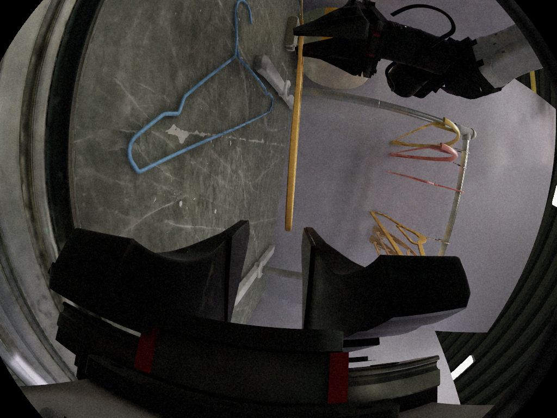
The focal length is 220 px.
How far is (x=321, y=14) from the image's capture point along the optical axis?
0.456 m

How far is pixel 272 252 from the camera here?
2.510 ft

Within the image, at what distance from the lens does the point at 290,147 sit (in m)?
0.132

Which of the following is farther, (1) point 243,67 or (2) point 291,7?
(2) point 291,7

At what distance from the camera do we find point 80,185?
10.9cm

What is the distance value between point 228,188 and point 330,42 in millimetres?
277

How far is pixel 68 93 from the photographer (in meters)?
0.082

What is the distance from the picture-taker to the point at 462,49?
0.537 feet

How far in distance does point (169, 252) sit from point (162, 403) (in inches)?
2.43

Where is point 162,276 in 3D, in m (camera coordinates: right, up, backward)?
(-0.028, -0.016, -0.046)

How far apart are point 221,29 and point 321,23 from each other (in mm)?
132

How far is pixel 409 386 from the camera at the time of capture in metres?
0.023

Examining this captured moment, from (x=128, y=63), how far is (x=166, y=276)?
0.175 m

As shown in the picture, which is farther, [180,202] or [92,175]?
[180,202]

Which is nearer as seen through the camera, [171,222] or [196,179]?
[171,222]

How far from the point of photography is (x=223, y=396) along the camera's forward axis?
0.024 m

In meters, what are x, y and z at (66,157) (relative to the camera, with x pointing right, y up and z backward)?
(-0.150, 0.037, -0.097)
